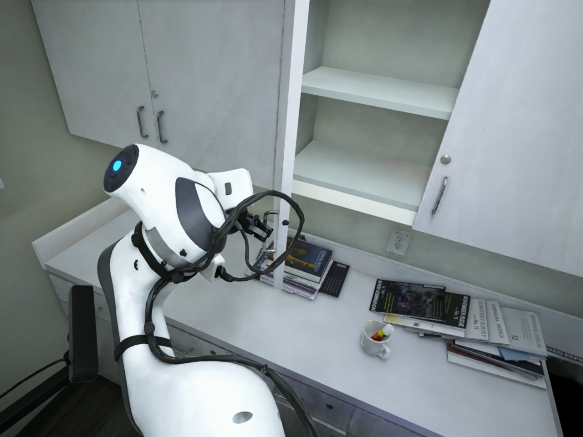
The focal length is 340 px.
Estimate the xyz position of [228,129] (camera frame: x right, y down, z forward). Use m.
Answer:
(-0.196, -0.278, 1.067)

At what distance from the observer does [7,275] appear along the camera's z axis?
1321 mm

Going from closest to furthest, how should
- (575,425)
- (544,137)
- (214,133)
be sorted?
(544,137)
(214,133)
(575,425)

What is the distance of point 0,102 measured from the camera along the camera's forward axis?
1.135 metres

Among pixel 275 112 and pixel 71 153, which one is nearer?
pixel 275 112

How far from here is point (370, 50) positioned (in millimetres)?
1099

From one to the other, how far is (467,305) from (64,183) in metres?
1.701

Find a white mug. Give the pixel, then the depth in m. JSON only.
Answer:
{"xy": [365, 344], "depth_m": 1.172}

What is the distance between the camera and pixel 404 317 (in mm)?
1310

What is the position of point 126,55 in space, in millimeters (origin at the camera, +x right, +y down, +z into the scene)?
(-521, -514, 1077)

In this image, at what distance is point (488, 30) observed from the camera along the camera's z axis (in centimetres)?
70.9

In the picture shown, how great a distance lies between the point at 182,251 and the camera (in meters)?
0.398

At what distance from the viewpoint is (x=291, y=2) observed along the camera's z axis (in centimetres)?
53.7

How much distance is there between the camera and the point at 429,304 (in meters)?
1.324

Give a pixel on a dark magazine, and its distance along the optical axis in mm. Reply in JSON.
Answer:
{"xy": [388, 297], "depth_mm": 1403}

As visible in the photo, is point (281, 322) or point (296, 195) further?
point (296, 195)

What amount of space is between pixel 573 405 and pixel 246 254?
1.635 meters

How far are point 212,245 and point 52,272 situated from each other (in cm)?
140.5

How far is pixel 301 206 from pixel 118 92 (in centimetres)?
81.5
